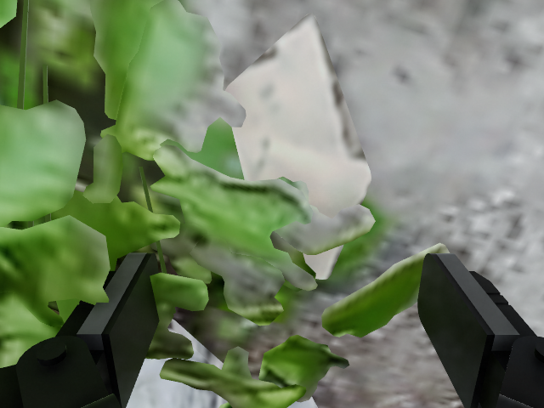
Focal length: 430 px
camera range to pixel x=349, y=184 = 17.3 cm
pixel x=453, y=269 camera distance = 11.1 cm
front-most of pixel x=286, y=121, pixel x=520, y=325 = pixel x=520, y=325
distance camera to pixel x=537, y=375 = 7.6 cm
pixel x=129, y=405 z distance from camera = 20.4 cm
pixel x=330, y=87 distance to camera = 15.9 cm
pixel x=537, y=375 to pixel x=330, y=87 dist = 11.3 cm
